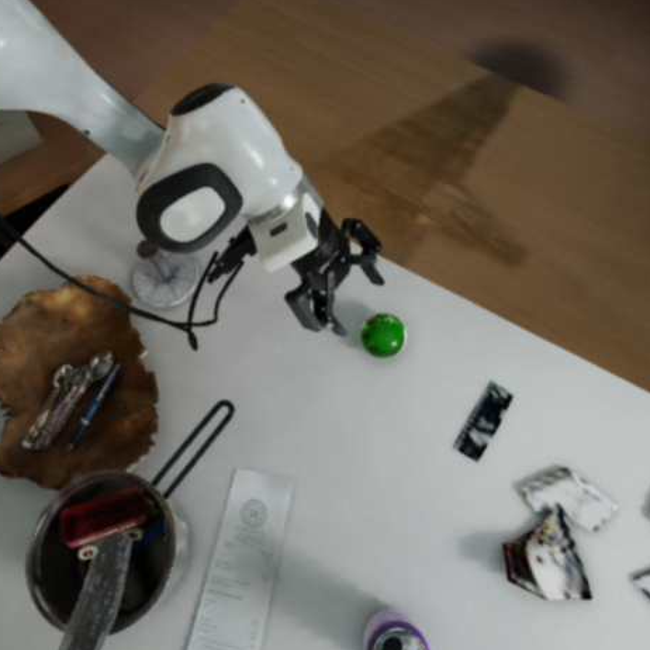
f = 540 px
The distance between the lens and the green ball at (391, 335) is 0.753 m.
Measured from the camera, the white paper sheet at (227, 590) is 0.682 m away.
Depth comparison of the wooden board at (28, 362) and the surface at (179, 52): the farther is the surface at (179, 52).
The camera sees the surface at (197, 26) at a depth of 2.090 m.
From the viewpoint of this photo, the surface at (18, 353) is 0.768 m away.
Seen from the camera, the surface at (311, 555) lies at a depth of 0.698 m.
Comparing how far the surface at (466, 130) and the surface at (231, 633) are from the camera, the farther is the surface at (466, 130).
